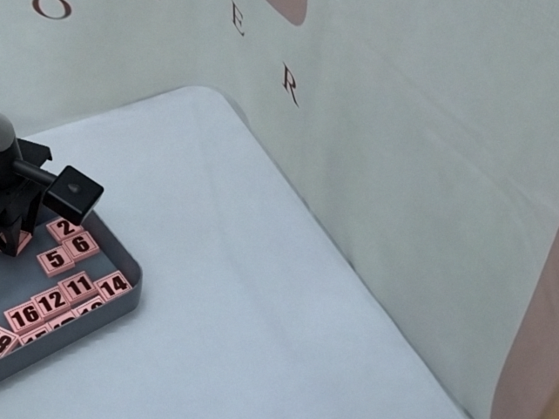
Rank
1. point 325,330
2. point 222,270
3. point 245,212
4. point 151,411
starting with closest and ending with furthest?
point 151,411, point 325,330, point 222,270, point 245,212

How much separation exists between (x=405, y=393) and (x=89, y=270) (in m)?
0.35

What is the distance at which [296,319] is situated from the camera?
0.87m

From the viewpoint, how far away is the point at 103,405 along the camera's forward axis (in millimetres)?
799

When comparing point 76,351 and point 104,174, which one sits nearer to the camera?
point 76,351

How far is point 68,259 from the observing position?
0.91m

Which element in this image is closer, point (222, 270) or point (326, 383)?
point (326, 383)

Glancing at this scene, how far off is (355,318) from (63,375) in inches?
11.32

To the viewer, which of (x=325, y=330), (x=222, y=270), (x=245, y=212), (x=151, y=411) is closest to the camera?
(x=151, y=411)

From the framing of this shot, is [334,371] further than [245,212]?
No

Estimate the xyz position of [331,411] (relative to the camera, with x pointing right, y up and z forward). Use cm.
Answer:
(4.7, -18.3, 79.2)

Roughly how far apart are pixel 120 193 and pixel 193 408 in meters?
0.30

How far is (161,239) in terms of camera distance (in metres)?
0.95

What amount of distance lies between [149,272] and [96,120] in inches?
10.48

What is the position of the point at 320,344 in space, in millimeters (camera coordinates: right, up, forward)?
(40, -130, 846)

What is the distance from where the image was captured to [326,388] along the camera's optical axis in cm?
81.0

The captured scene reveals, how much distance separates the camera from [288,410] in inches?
31.23

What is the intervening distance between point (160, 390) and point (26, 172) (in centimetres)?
23.6

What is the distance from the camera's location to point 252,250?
93.4cm

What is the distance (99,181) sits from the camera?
101.3 centimetres

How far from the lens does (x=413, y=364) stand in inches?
32.61

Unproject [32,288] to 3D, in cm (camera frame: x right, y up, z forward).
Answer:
(-25.2, -8.1, 89.0)

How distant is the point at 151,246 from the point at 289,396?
0.24 m
